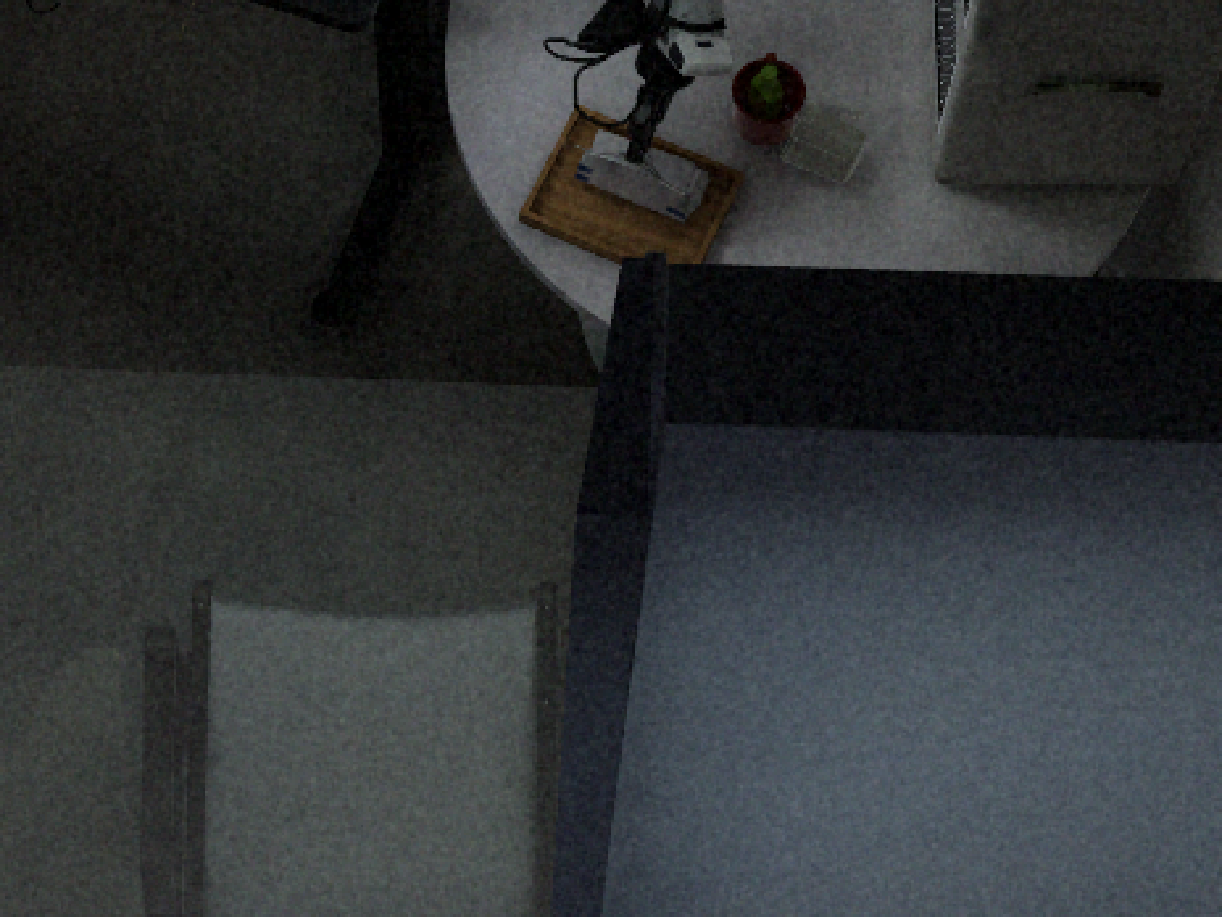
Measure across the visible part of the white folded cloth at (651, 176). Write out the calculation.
Real size ≈ 16.4 cm
Endpoints: (582, 148), (701, 197)
Size in the image = sqrt((701 - 582)^2 + (197 - 148)^2) = 129 px
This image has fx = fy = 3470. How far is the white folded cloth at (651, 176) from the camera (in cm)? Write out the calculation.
Distance from the camera = focal length * real size / size in the image = 3470 * 16.4 / 129 = 441.1 cm
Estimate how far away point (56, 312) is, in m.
5.169
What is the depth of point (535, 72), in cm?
443.2
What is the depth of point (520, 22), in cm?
446.2
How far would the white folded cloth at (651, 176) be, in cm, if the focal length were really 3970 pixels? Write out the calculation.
Distance from the camera = focal length * real size / size in the image = 3970 * 16.4 / 129 = 504.7 cm
